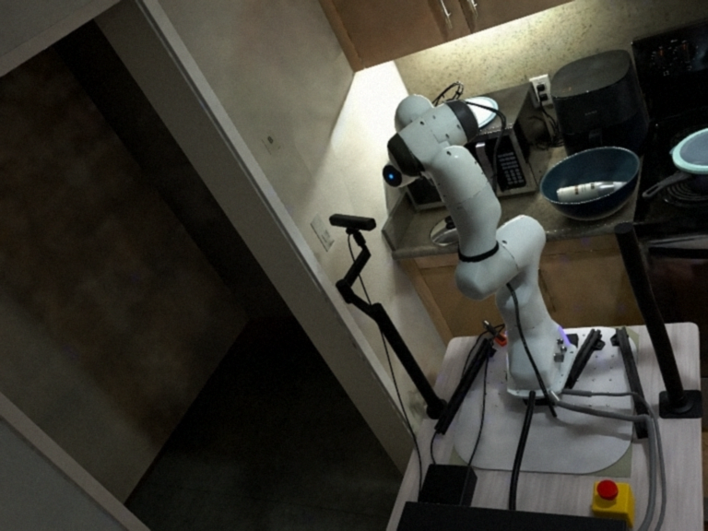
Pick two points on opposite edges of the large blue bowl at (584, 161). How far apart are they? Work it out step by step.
Physical span: about 29.1 cm
Opposite edges: (551, 204), (639, 160)
Apparent span = sqrt((639 - 551)^2 + (204 - 160)^2) = 98 px
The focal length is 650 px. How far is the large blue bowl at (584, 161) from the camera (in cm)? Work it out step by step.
Distance from the camera = focal length * physical span / apparent span = 650 * 29.1 / 98 = 193.0 cm
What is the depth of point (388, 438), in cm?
247.5
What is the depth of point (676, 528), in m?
1.276
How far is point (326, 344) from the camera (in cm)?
221.4
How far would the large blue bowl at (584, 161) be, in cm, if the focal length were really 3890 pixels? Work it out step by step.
Distance from the camera = focal length * physical span / apparent span = 3890 * 29.1 / 98 = 1155.1 cm
